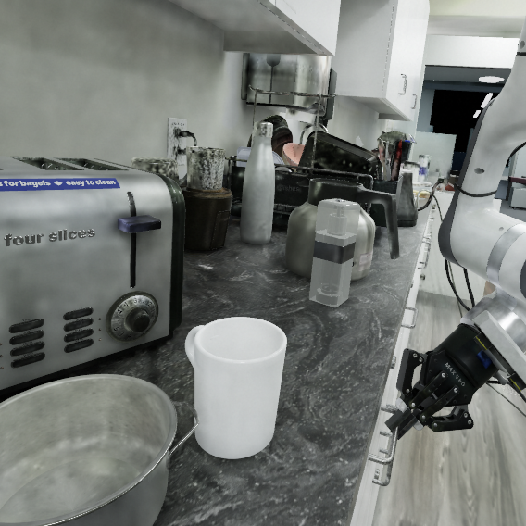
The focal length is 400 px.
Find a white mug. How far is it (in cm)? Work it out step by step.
Position in the image: (241, 412)
Endpoints: (194, 388), (280, 388)
Span in the image = 280 − 194 = 86 px
Physical span ≈ 6.6 cm
Distance from the camera = focal length × physical span / span in the image = 400 × 6.6 / 86 = 30.7 cm
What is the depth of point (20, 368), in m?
0.342
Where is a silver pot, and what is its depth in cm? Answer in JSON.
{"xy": [103, 446], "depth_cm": 29.9}
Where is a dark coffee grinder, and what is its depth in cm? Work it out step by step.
Position in the image: (215, 207)
Endpoints: (206, 147), (206, 250)
Span in the image = 250 − 147 = 103 px
Physical span ≈ 20.1 cm
Distance from the camera = focal length × physical span / span in the image = 400 × 20.1 / 103 = 78.1 cm
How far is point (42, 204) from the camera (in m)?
0.332
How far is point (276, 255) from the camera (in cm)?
82.1
